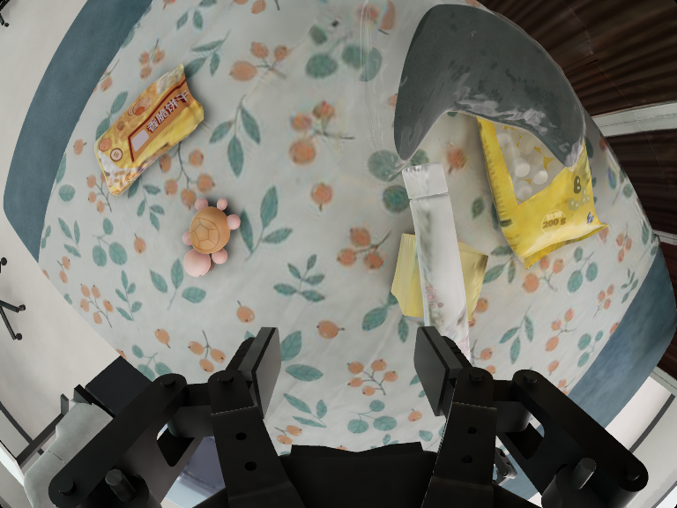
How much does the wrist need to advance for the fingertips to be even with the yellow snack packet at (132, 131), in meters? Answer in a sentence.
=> Looking down the gripper's axis, the fingertips are behind the yellow snack packet at (132, 131) by 0.169 m.
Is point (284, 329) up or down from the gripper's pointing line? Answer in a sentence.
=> To aim directly at point (284, 329), the end effector must shift, in its own frame, down.
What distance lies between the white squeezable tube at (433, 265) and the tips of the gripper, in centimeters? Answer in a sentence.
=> Distance from the claw tips to the white squeezable tube at (433, 265) is estimated at 11.5 cm.
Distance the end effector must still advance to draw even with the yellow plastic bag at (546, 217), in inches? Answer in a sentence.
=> The forward distance from the fingertips along the gripper's axis to the yellow plastic bag at (546, 217) is 5.8 in.
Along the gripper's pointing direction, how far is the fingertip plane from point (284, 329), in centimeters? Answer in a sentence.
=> The axial distance from the jaws to point (284, 329) is 18.8 cm.
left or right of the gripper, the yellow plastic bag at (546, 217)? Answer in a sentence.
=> To bring the tool in line with the yellow plastic bag at (546, 217), nudge it right.
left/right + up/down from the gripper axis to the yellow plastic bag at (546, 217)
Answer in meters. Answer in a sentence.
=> Aligning the claw with the yellow plastic bag at (546, 217) in the gripper's own frame takes 0.222 m right and 0.052 m up.
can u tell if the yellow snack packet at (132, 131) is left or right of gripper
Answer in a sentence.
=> With respect to the fingers, the yellow snack packet at (132, 131) is located on the left.
